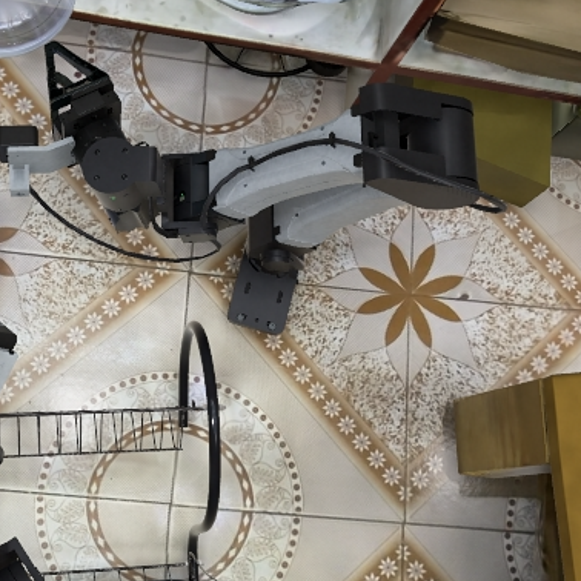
The range from the camera to point (265, 200) is 1098 millimeters.
The range from the camera to point (580, 378) is 1128 millimeters.
The range from the camera to point (288, 222) is 1193 millimeters.
The range from the camera to point (520, 423) is 1195 millimeters.
The range from the camera to point (54, 151) is 1133 millimeters.
The range from the camera to point (332, 180) is 1048 millimeters.
The distance of point (265, 200) from point (54, 151) is about 225 millimeters.
